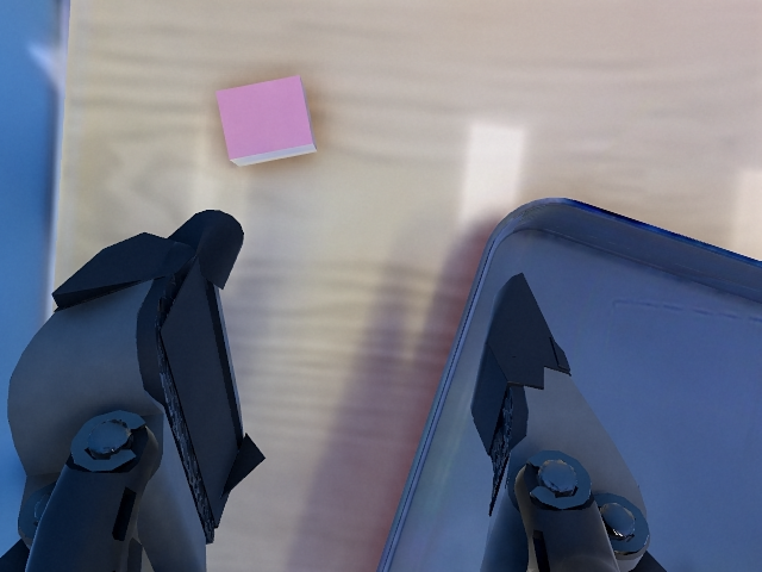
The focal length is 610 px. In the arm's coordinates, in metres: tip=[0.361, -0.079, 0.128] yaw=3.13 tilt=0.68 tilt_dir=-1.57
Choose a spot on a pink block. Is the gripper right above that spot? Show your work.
Pink block: at (261, 124)
Spot straight below the gripper: (371, 282)
Error right in the image ~ -0.039 m
Error up in the image ~ 0.054 m
Image right, in the arm's axes = (cos(yaw), sin(yaw)) = (cos(3.13), sin(3.13)) = (-1.000, 0.012)
Image up, in the arm's axes = (-sin(yaw), cos(yaw)) = (-0.012, -1.000)
Move = error right * image right + error up * image up = -0.039 * (-1.000, 0.012) + 0.054 * (-0.012, -1.000) = (0.038, -0.054) m
Goal = tip + move = (0.361, -0.079) + (0.038, -0.054) = (0.399, -0.133) m
Length of the move = sqrt(0.038**2 + (-0.054)**2) = 0.066 m
Lined up (within 0.02 m)? 0.066 >= 0.02, so no
